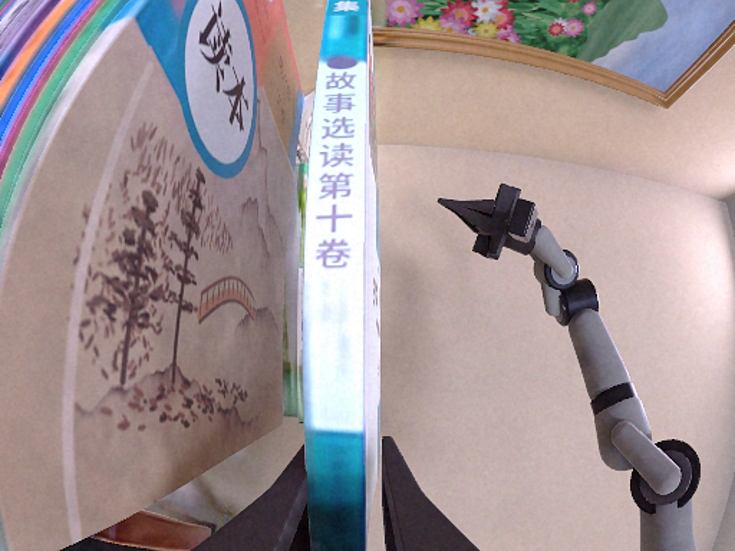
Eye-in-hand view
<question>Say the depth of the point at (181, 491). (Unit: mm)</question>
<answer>857</answer>
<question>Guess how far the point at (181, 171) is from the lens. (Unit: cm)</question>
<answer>8.1</answer>
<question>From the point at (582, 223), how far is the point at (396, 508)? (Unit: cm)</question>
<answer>126.9</answer>
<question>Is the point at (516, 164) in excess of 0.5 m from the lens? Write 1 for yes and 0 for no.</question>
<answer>1</answer>
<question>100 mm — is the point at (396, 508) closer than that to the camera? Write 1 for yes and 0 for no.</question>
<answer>1</answer>
